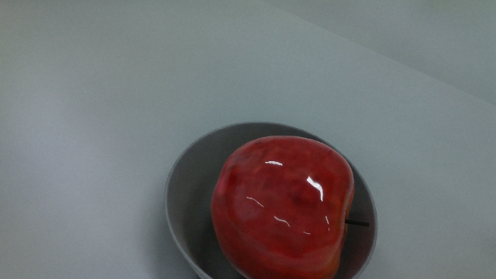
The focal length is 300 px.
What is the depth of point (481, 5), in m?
0.67
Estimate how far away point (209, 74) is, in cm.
33.2
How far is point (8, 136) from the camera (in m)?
0.23
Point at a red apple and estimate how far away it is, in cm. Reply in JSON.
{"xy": [288, 221], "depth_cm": 12.9}
